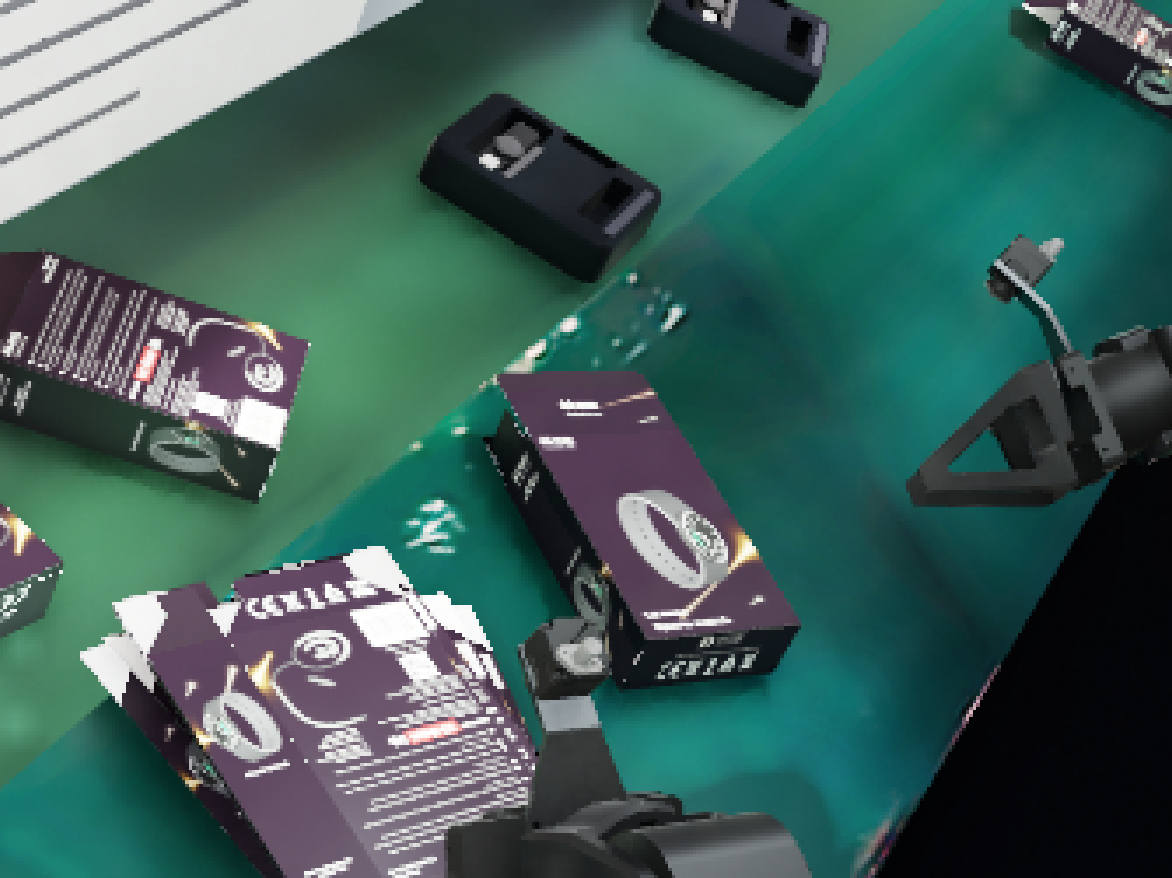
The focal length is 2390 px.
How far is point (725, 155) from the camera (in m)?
1.81
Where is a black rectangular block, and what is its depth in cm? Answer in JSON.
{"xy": [505, 162], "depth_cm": 161.2}
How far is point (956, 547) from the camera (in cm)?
147.7
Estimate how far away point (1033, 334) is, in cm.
172.2
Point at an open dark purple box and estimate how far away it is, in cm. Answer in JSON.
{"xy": [613, 554], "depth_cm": 125.7}
